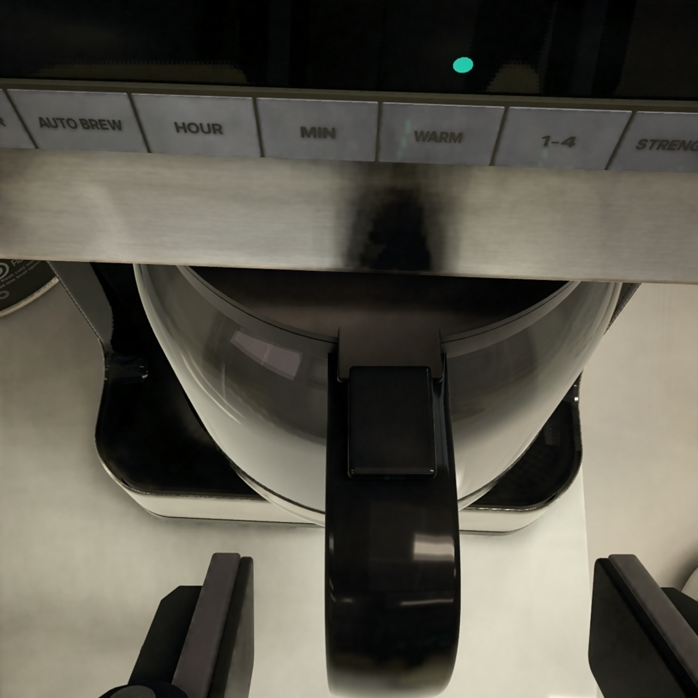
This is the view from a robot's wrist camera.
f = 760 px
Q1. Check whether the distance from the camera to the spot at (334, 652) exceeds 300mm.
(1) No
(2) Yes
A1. (1) No

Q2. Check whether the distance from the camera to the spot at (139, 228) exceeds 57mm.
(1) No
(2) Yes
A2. (2) Yes

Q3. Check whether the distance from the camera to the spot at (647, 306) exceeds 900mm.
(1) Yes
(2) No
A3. (2) No

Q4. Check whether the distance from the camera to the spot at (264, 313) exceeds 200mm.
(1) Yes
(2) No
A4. (2) No

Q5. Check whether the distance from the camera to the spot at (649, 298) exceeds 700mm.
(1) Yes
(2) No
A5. (2) No

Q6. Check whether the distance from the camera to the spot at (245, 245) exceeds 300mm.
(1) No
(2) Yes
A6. (1) No

